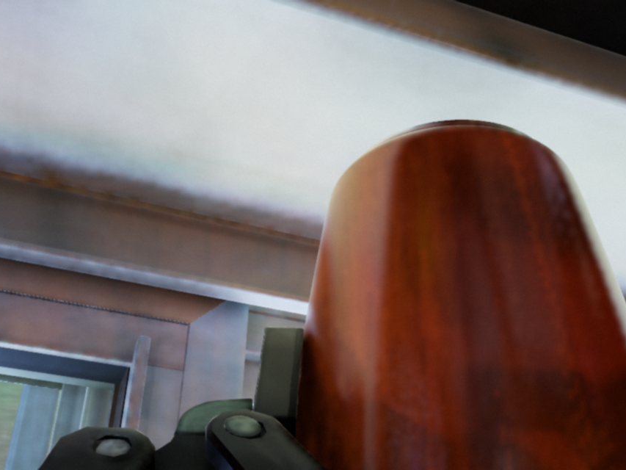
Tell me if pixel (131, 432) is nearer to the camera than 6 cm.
no
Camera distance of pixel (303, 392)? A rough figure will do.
15 cm
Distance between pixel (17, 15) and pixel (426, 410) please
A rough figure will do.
13 cm
